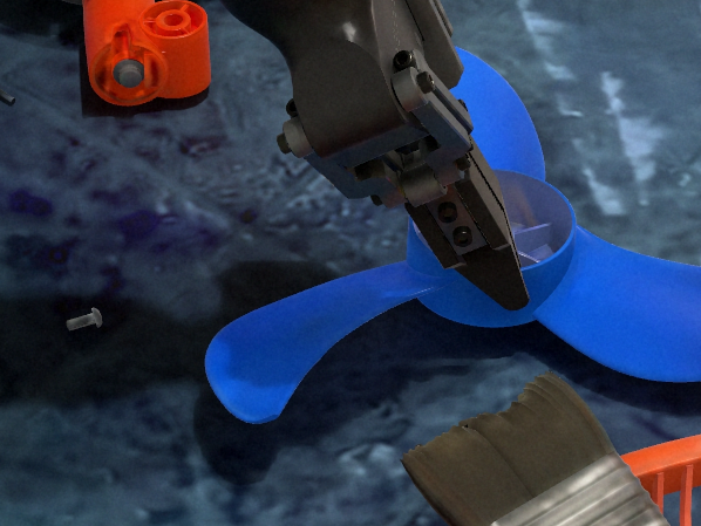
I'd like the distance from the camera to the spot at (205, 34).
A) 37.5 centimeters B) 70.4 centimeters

B

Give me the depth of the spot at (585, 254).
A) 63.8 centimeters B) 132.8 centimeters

A

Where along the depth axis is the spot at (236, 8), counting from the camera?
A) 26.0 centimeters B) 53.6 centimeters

B

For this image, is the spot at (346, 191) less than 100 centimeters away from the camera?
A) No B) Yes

B

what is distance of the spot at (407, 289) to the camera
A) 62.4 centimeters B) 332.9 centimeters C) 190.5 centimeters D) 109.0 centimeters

A

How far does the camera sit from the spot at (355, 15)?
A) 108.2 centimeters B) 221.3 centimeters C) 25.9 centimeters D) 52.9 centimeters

D

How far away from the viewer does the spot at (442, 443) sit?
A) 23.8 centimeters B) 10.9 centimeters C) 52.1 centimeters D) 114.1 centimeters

C

